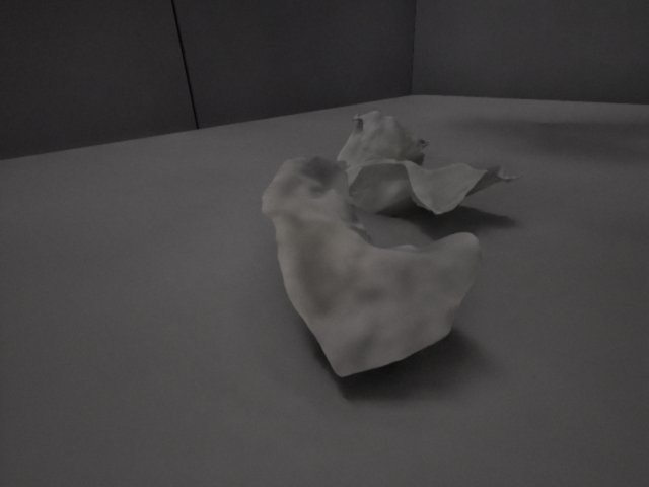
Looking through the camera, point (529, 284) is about 4.0 in away.
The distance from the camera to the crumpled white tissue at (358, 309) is 2.7 in.
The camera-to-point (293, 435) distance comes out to 2.5 in.
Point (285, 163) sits 4.5 in from the camera.
